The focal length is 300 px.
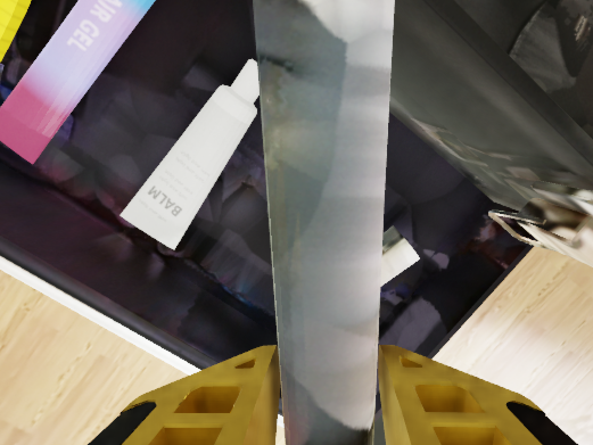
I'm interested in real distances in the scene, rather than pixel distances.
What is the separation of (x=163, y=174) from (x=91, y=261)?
65mm

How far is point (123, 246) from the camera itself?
0.223 m

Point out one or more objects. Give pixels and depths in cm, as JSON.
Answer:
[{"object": "white balm tube", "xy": [209, 147], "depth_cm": 19.0}, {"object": "grey tube", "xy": [324, 273], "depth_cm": 7.5}]

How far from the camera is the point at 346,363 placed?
0.260 feet

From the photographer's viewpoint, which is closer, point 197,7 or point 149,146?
point 197,7

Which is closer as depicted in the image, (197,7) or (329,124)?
(329,124)

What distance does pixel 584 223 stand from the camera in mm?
105

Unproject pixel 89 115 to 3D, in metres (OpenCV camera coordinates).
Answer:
(-0.136, -0.073, 0.201)

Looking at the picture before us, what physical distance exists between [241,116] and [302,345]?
14.5cm

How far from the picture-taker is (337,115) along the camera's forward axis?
0.068 metres

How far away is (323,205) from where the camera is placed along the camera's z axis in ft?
0.236

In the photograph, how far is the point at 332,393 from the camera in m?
0.080

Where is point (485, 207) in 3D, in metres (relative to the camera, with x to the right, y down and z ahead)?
(0.147, -0.014, 0.228)

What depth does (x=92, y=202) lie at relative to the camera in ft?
0.721

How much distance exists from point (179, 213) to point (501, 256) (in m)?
0.217

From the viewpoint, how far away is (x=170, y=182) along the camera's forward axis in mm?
204

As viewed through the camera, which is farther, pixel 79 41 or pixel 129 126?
pixel 129 126

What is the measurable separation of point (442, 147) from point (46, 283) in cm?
25.8
